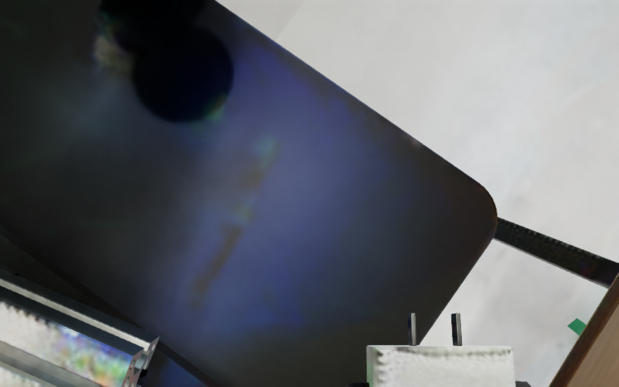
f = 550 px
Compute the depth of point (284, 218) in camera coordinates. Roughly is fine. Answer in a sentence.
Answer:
Judging by eye, point (284, 218) is 11 inches from the camera.
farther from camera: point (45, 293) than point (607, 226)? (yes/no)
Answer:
no
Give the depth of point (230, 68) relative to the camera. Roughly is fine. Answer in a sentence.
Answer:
Point (230, 68) sits 11 inches from the camera.
